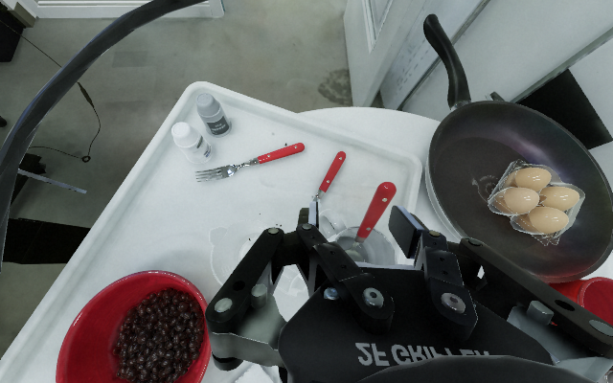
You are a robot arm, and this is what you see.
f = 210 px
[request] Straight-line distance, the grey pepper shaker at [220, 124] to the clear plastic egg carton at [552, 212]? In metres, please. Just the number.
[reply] 0.529
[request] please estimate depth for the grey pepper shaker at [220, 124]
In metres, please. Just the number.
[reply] 0.360
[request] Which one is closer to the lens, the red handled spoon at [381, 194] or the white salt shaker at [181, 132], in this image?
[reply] red handled spoon
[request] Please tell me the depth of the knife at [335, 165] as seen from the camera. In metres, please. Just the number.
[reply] 0.373
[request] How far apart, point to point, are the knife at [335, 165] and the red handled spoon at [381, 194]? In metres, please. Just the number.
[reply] 0.179
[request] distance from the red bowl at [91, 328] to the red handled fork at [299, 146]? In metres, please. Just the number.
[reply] 0.368
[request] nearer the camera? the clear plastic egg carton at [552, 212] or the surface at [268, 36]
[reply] clear plastic egg carton at [552, 212]
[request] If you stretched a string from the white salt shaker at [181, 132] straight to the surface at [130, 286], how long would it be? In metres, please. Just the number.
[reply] 0.213
